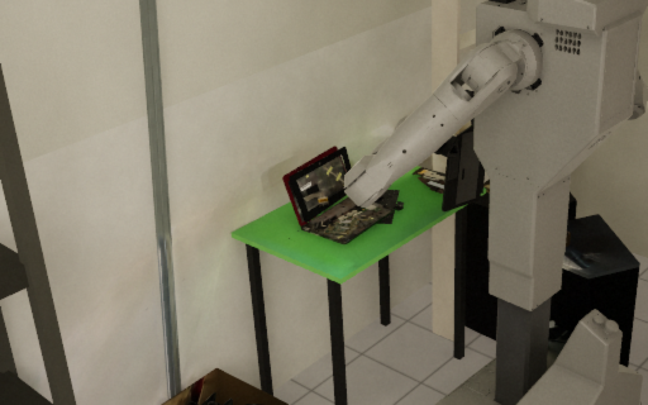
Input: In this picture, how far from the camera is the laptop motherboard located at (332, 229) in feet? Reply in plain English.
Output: Approximately 10.0 ft.
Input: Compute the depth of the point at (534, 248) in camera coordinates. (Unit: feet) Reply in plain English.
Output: The camera is 8.6 ft from the point at (534, 248).
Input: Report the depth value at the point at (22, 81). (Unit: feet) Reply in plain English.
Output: Roughly 7.8 ft from the viewpoint.
